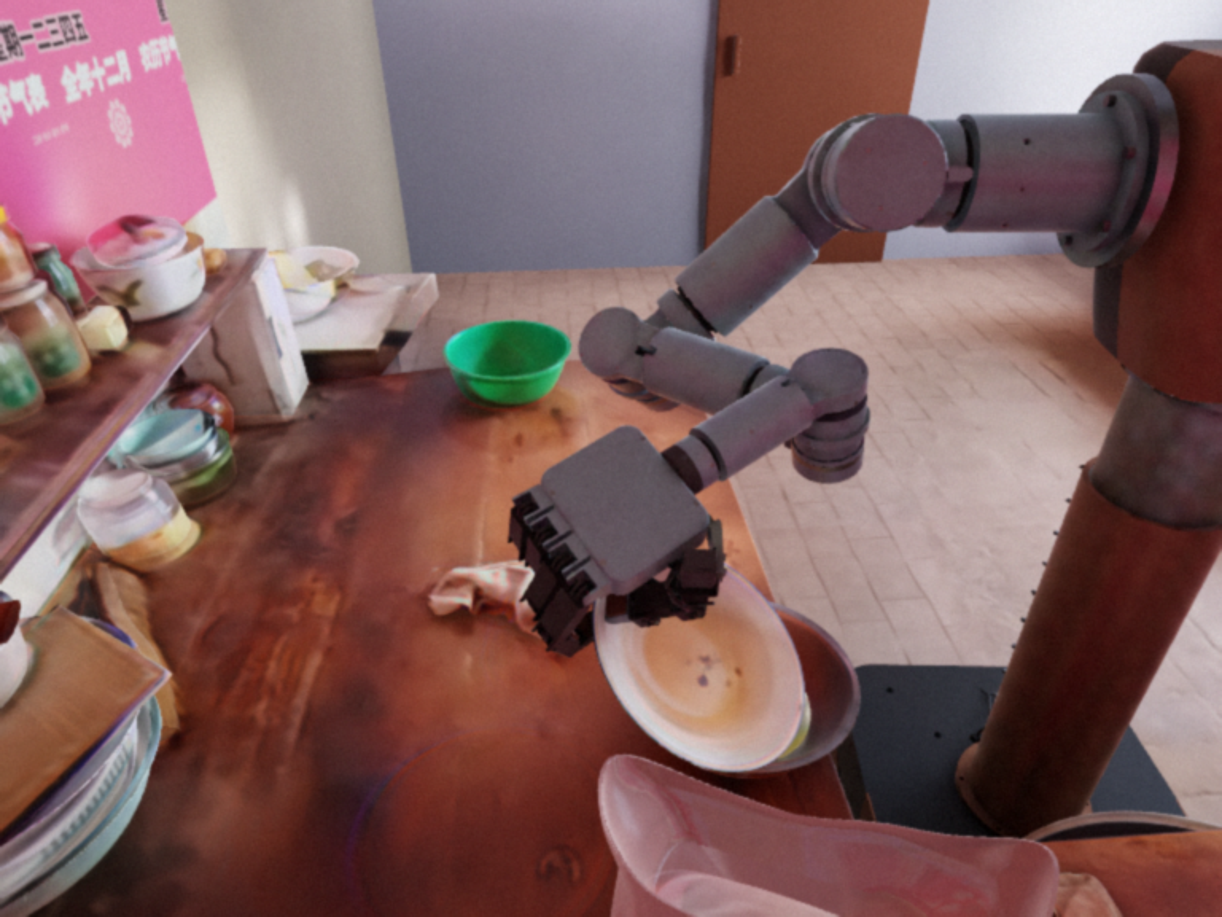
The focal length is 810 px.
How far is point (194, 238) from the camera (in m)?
1.167
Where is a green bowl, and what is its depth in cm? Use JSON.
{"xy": [492, 352], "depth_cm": 146.7}
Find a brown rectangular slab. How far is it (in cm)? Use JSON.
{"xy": [105, 683], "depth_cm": 67.8}
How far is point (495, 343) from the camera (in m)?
1.464
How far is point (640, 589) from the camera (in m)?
0.630
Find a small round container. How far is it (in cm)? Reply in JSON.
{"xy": [128, 500], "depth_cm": 104.8}
